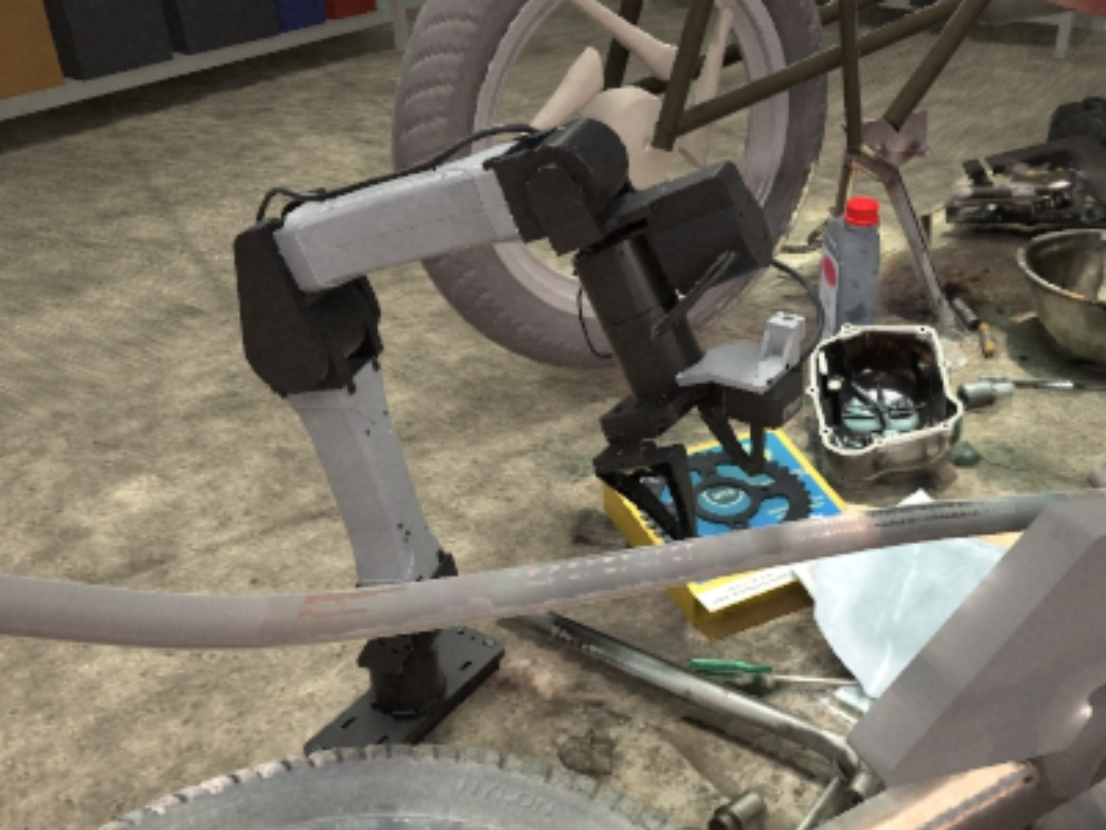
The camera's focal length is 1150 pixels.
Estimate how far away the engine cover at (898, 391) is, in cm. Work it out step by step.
Physical size ≈ 17.5 cm
Edge pixels: (813, 414), (948, 378)
Apparent size = sqrt((948 - 813)^2 + (414 - 378)^2) = 140 px
Distance = focal length * physical size / apparent size = 1150 * 17.5 / 140 = 143.8 cm
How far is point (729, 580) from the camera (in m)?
1.158
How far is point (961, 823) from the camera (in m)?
0.436
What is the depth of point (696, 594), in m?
1.141
